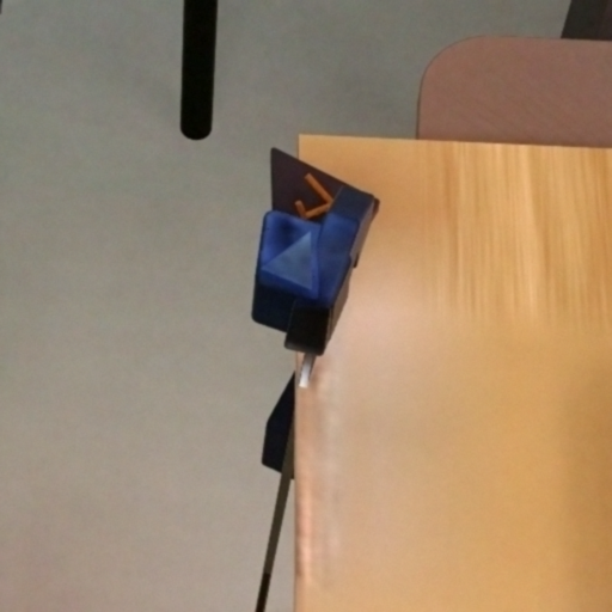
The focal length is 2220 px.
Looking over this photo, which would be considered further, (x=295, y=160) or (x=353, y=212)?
(x=295, y=160)

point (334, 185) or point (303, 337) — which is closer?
point (303, 337)

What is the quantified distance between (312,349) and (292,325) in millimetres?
16

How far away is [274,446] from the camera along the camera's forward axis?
1087mm

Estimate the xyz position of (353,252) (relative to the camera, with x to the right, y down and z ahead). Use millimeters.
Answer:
(21, -24, 995)

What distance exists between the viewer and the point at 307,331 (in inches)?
38.30

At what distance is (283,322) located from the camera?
0.988 meters

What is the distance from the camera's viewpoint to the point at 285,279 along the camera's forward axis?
0.969 meters

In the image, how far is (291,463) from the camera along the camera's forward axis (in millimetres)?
1061

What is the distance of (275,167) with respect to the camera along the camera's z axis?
1073 millimetres

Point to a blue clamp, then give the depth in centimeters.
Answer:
[307,207], 106.2 centimeters

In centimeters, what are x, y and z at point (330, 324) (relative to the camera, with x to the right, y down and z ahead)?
(1.1, 0.8, 98.0)

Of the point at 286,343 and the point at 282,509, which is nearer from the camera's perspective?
the point at 286,343

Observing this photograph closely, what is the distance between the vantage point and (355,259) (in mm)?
1013

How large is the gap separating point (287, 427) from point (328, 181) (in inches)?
4.75

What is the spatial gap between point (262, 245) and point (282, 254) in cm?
1.0

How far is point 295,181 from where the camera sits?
106.9 cm
